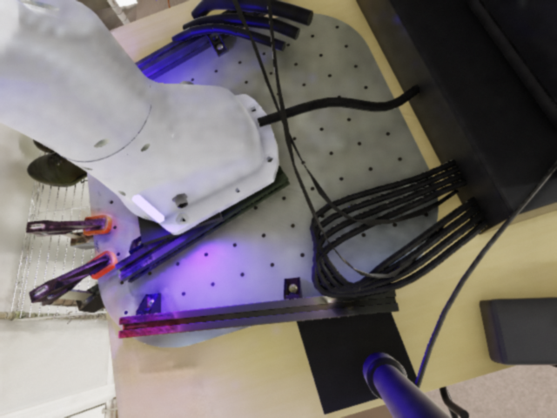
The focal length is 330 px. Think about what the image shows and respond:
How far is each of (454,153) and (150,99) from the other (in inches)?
13.31

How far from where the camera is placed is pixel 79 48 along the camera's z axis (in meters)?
0.225

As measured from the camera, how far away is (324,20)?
53.0cm

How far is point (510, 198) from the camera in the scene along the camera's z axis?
1.082ft

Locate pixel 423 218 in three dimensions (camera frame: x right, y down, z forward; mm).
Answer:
(179, 11, 414)

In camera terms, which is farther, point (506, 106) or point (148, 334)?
point (148, 334)

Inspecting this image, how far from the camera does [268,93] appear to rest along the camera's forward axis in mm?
505

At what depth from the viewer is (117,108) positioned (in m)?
0.272

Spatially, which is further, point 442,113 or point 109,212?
point 109,212

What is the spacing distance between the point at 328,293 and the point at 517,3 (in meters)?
0.340

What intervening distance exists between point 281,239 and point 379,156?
172 millimetres

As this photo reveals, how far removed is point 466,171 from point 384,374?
0.786 ft

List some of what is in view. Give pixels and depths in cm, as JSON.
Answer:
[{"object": "wire shelf rack", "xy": [16, 318], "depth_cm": 99.5}]

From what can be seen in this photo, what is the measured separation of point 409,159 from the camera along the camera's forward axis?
1.442ft

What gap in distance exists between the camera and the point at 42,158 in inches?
42.46

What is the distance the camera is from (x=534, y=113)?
0.352 m

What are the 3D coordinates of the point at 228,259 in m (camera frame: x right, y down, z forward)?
(-0.065, 0.065, 0.437)

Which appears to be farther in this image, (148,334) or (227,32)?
(227,32)
